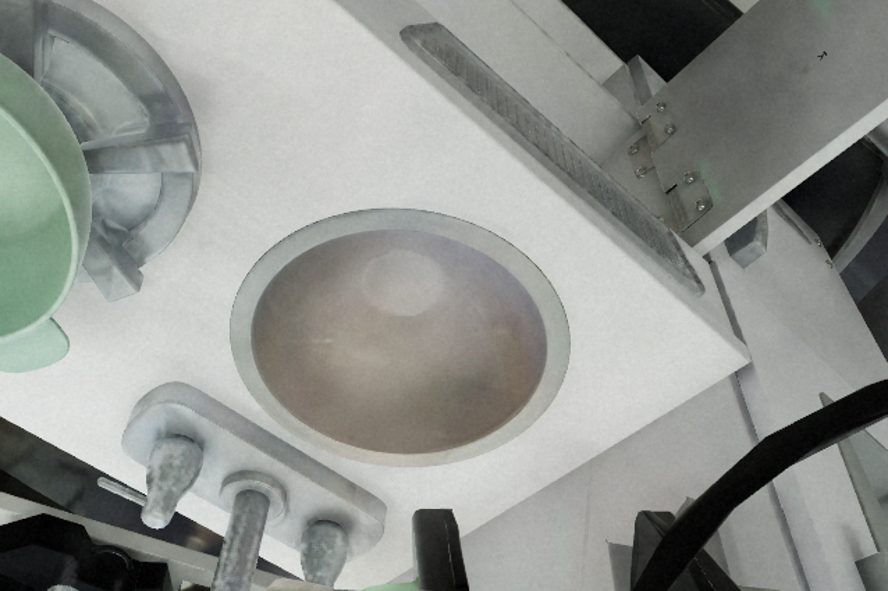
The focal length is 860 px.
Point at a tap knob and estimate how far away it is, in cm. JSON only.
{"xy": [318, 556], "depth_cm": 46.9}
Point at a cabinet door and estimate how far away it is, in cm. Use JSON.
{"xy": [714, 109], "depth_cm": 53.1}
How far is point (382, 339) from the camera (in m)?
0.484
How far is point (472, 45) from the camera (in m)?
0.586
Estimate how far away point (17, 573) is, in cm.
94.4
